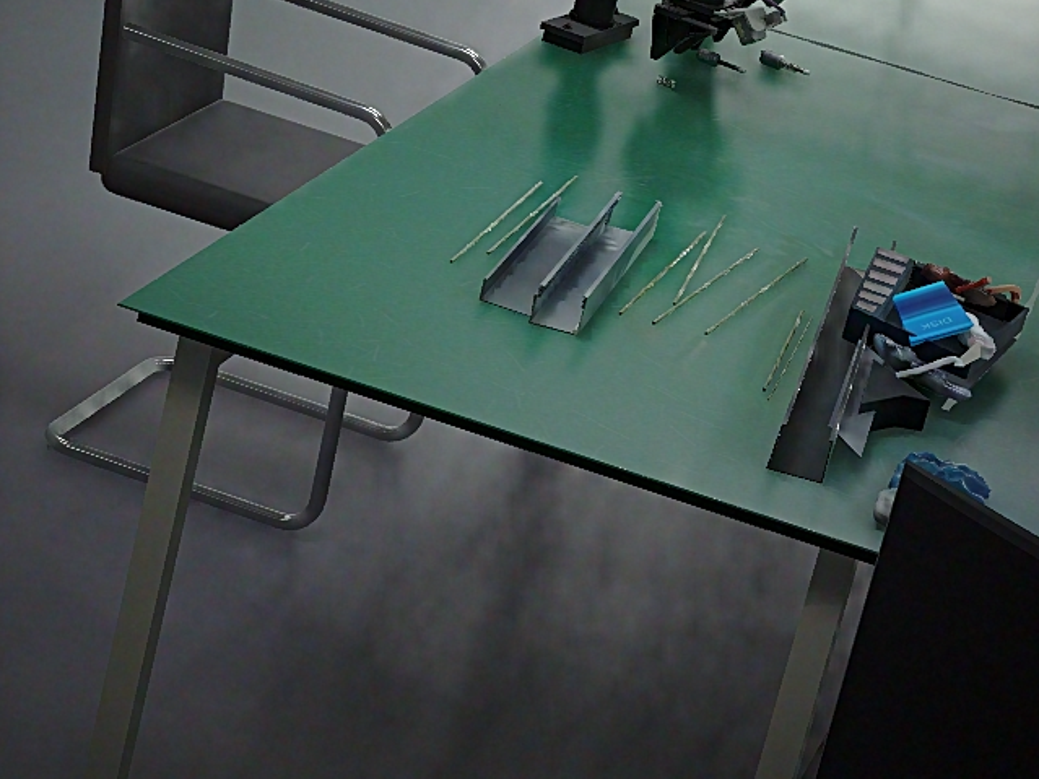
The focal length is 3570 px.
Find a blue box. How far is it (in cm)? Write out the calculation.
Position in the image: (943, 319)
Edge pixels: (900, 322), (959, 304)
Size in pixels = sqrt((959 - 900)^2 + (322 - 304)^2) = 62 px
True size: about 7.4 cm
Distance = focal length * true size / size in pixels = 3570 * 7.4 / 62 = 426.1 cm
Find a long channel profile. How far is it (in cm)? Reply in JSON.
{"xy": [836, 405], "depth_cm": 401.1}
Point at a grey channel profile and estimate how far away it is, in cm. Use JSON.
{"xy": [582, 295], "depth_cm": 424.3}
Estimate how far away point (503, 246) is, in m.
4.36
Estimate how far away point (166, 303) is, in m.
3.88
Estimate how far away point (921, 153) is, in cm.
525.9
